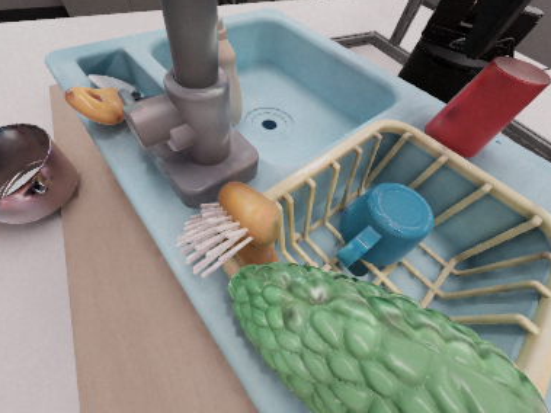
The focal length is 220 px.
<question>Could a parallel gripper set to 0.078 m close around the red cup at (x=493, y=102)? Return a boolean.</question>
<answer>True</answer>
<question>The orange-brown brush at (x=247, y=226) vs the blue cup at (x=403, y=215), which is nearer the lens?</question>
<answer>The orange-brown brush</answer>
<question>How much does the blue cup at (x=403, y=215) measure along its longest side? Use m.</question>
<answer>0.075 m</answer>
